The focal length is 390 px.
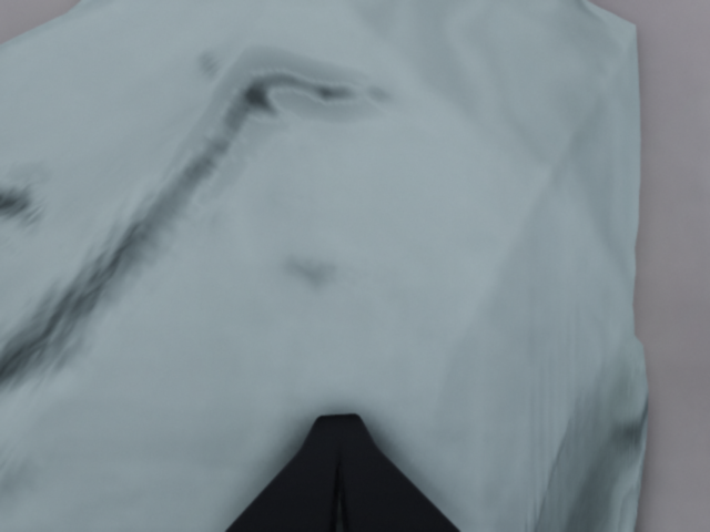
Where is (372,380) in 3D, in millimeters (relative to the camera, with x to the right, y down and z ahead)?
(4, 28, 94)

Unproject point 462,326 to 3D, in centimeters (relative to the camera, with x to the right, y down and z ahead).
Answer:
(2.8, 1.6, 10.3)

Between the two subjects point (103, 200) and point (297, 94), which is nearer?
point (103, 200)

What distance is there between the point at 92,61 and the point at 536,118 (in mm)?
157

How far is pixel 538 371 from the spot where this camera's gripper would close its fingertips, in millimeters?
59

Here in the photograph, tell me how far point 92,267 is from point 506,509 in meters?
0.115

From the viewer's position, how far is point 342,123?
13.0 centimetres

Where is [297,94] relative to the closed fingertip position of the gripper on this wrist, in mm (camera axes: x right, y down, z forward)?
(-15, -99, 23)

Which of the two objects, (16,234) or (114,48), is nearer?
(16,234)

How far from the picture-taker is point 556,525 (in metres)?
0.109

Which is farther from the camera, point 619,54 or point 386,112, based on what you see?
point 619,54

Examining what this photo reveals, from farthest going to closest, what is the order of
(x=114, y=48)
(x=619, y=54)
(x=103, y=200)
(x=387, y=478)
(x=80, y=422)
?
1. (x=619, y=54)
2. (x=114, y=48)
3. (x=103, y=200)
4. (x=80, y=422)
5. (x=387, y=478)

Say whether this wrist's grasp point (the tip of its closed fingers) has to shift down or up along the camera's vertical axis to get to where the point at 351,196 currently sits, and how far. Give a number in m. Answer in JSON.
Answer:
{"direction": "up", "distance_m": 0.061}

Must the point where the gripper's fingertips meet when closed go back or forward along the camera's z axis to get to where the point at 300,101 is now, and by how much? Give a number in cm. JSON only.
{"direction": "forward", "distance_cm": 2.2}

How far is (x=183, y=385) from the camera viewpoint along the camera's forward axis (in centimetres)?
8.9

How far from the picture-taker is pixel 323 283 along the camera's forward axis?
0.334ft

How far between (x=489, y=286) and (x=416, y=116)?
0.066m

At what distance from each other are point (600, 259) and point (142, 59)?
0.589 ft

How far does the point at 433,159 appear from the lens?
0.420 feet

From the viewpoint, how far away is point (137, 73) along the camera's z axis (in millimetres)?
131

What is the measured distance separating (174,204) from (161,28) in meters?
0.080

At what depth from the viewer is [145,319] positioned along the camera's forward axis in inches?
3.65

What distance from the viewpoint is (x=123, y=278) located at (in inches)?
3.74

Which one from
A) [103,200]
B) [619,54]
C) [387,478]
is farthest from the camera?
[619,54]

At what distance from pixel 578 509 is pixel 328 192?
0.120m

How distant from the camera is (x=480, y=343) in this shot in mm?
104

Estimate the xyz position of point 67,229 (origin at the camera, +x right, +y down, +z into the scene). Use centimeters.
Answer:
(-7.4, -0.9, 10.1)
